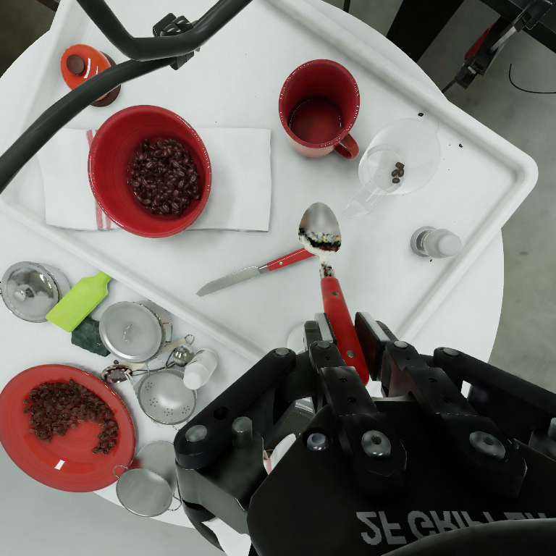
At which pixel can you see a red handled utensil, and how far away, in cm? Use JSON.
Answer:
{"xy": [318, 236], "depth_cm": 26.7}

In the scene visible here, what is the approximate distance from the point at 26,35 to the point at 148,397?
4.791ft

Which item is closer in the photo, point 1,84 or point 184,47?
point 184,47

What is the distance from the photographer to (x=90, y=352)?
493mm

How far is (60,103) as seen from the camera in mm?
87

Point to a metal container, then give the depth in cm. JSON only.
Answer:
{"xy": [153, 481], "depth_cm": 52.6}

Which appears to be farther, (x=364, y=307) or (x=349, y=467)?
(x=364, y=307)

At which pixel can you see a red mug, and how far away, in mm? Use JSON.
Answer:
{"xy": [318, 106], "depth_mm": 388}

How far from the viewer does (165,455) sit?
0.487 metres

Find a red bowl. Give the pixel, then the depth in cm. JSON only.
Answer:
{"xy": [129, 132], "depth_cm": 37.9}

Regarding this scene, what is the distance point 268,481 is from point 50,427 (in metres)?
0.648

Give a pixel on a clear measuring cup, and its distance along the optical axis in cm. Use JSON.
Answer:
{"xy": [416, 156], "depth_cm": 36.3}

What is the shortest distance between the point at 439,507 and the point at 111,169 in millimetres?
468

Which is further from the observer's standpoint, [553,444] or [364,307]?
[364,307]

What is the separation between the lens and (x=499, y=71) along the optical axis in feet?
3.249

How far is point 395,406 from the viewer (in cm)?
8.9

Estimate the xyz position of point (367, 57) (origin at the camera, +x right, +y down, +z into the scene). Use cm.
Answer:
(11.2, -27.6, 35.4)

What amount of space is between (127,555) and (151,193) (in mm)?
720

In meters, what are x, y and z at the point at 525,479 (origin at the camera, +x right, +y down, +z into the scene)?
(0.058, 0.047, 0.067)

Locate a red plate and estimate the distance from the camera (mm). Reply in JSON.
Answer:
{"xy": [90, 469], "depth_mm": 528}

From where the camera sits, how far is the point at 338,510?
0.197ft

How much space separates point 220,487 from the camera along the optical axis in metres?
0.070

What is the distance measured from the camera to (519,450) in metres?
0.074
